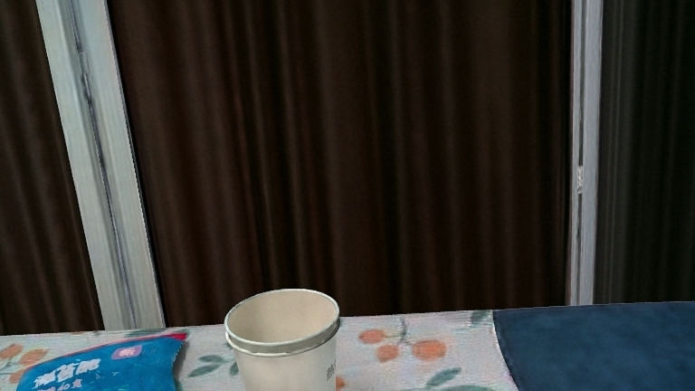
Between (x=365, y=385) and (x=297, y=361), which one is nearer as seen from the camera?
(x=297, y=361)

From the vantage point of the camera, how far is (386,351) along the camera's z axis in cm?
57.7

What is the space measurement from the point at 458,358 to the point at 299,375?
157 millimetres

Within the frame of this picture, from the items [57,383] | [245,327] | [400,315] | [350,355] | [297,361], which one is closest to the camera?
[297,361]

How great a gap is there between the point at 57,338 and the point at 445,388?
33.8cm

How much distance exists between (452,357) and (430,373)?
0.083 ft

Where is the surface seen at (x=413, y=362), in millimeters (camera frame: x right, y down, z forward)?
(49, 125, 560)

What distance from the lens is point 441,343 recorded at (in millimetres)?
580

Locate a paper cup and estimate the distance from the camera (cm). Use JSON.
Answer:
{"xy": [252, 321], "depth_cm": 49.5}

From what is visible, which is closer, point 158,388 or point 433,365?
point 158,388

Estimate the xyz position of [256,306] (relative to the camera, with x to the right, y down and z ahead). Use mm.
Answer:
(-60, 74, 496)

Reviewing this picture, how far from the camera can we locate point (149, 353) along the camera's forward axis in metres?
0.559

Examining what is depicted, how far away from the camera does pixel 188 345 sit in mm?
612

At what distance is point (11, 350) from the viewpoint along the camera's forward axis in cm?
62.8

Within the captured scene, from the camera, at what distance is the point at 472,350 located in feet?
1.861

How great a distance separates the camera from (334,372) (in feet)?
1.556

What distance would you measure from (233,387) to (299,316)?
92 millimetres

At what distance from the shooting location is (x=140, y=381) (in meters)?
0.519
